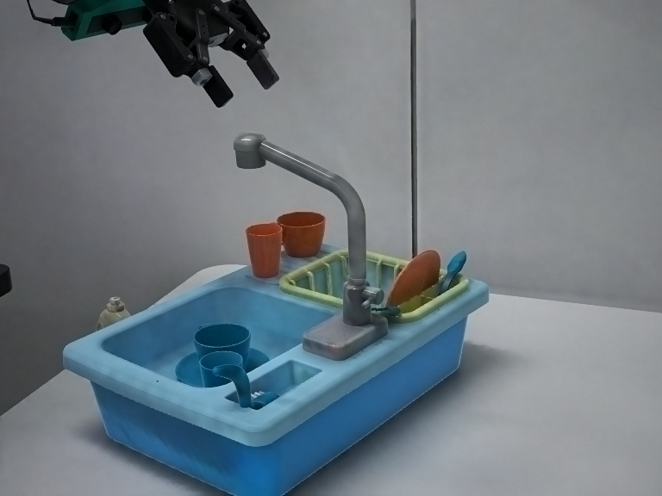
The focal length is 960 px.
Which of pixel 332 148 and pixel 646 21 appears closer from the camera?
pixel 646 21

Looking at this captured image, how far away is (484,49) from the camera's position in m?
1.19

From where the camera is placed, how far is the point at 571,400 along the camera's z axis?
1010mm

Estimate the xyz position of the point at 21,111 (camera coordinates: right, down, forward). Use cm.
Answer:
(-47.2, -20.9, 147.1)

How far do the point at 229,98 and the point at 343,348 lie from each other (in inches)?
10.70

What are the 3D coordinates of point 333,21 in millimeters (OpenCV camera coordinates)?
(3, -293, 1246)

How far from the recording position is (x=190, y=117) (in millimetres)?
1369

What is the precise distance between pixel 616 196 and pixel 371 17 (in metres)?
0.38

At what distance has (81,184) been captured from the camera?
1.48 meters

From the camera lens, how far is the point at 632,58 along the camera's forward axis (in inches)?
44.46

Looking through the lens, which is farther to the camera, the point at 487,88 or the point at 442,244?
the point at 442,244

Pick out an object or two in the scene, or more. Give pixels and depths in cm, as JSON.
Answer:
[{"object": "orange tumbler", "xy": [267, 249], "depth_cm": 106.8}, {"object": "orange cup", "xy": [310, 227], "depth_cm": 112.2}, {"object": "grey toy faucet", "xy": [349, 324], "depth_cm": 92.8}, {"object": "blue utensil", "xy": [250, 401], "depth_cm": 81.4}]

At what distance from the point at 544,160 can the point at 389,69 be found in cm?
23.0

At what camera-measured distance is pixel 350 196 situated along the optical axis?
0.89 metres

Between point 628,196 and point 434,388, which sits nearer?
point 434,388

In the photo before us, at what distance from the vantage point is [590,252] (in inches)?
48.26

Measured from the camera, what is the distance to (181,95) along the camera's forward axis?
4.469 ft

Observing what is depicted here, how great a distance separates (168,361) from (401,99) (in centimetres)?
46.7
